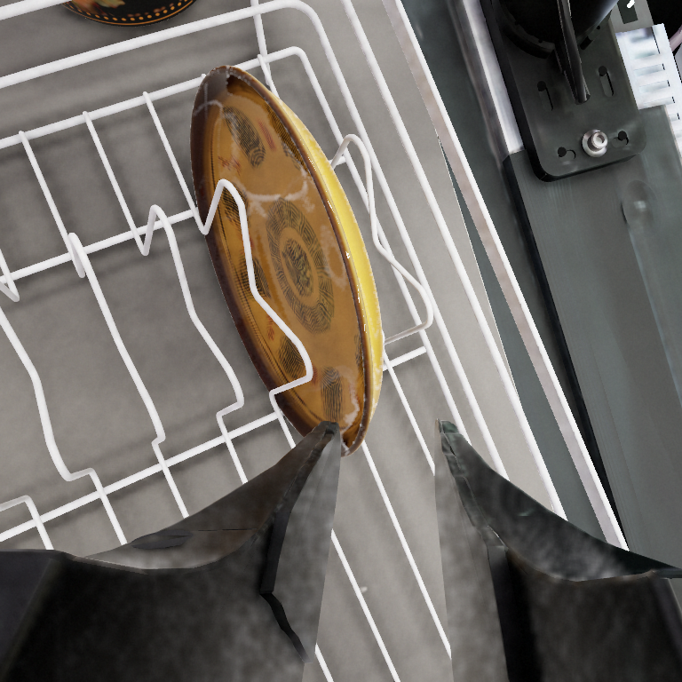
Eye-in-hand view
Point (x=421, y=2) sideways from the fingers: how far? (in inches) Right by 0.8 inches.
Point (x=659, y=455) sideways from the fingers: how far? (in inches) Right by 6.6 inches.
Point (x=72, y=246) sideways from the fingers: how far? (in inches) Left by 4.7 inches.
Along the approach direction, how far is point (x=421, y=2) past the fingertips? (in inches) Roughly 10.9 inches.
Robot, how far forward along the gripper's pointing direction is point (x=659, y=455) from your fingertips? (in inches) Roughly 2.8 inches.
Along the approach vector, what's the offset from the TCP to point (x=72, y=246)? (in inches) Roughly 2.8 inches.
